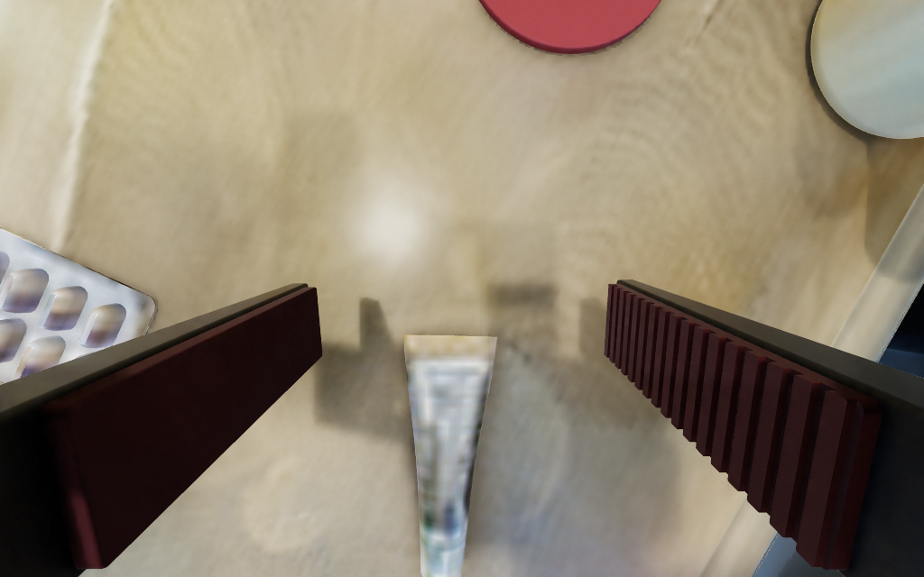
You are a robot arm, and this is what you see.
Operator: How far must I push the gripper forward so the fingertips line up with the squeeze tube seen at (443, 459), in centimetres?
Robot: about 1.8 cm
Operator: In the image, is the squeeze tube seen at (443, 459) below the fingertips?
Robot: yes
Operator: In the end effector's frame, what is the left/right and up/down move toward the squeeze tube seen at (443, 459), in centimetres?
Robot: left by 0.8 cm, down by 6.7 cm
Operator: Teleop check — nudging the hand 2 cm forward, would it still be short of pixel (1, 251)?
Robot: yes
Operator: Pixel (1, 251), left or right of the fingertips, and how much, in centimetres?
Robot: left by 18.8 cm
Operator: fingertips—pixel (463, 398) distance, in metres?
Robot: about 0.051 m
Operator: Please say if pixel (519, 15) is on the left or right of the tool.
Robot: right
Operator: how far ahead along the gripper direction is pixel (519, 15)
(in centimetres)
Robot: about 5.4 cm
